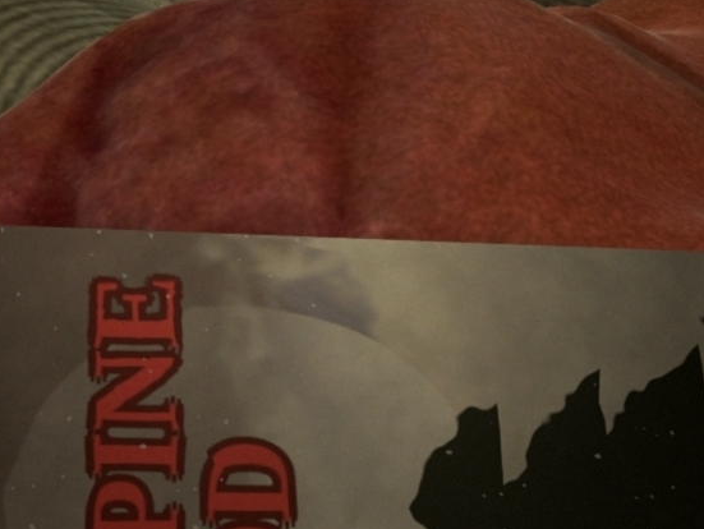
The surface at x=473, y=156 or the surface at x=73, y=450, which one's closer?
The surface at x=73, y=450

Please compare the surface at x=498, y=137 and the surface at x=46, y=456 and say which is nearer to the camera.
The surface at x=46, y=456

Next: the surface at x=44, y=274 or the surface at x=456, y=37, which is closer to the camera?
The surface at x=44, y=274

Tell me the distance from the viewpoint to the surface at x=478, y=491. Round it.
0.30 m

